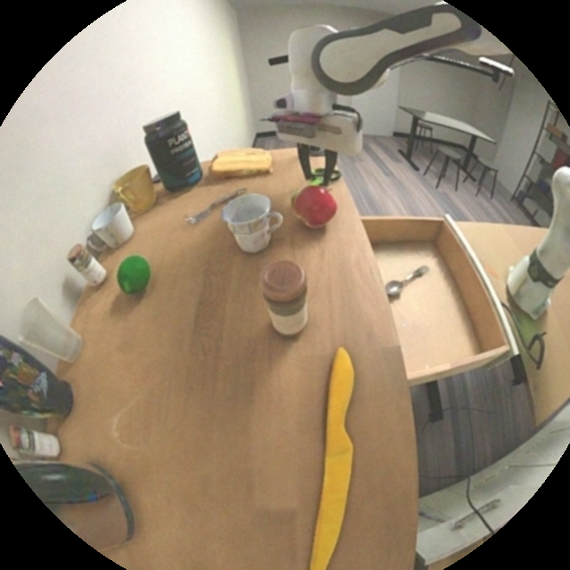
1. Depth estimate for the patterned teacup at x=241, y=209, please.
390 millimeters.
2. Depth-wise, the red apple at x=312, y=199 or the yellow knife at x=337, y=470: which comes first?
The yellow knife.
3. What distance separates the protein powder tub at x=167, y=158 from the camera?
477 millimeters.
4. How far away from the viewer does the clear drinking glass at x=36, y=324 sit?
200 millimeters.
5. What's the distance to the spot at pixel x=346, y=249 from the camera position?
386 millimeters.
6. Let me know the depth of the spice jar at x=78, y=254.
321 millimeters.
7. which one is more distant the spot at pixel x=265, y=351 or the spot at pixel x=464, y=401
The spot at pixel x=464, y=401.
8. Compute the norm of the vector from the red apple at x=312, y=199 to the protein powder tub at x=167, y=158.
424 millimeters.
